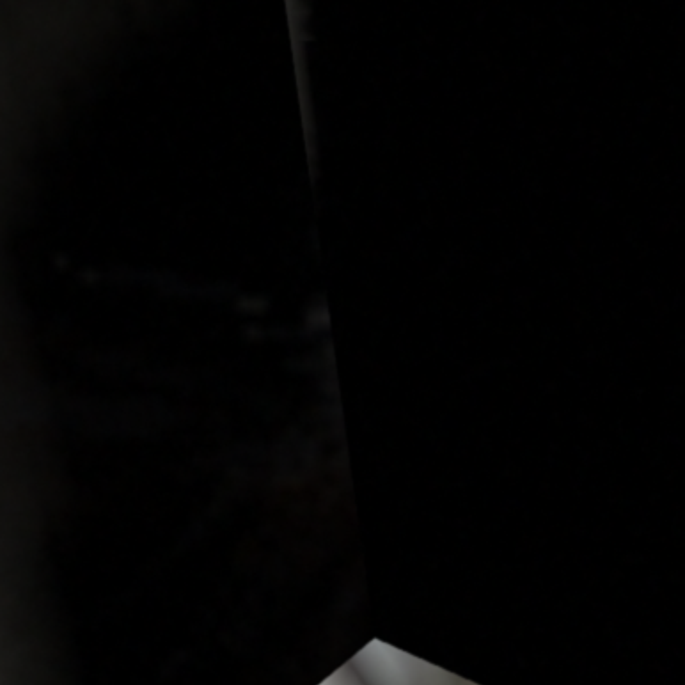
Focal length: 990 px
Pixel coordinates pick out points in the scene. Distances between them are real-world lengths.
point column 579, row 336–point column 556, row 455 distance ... 0.39 m
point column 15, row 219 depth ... 2.39 m
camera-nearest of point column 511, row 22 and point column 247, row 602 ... Point column 511, row 22
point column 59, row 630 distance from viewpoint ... 2.65 m
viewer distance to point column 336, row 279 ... 3.19 m
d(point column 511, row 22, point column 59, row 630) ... 1.97 m
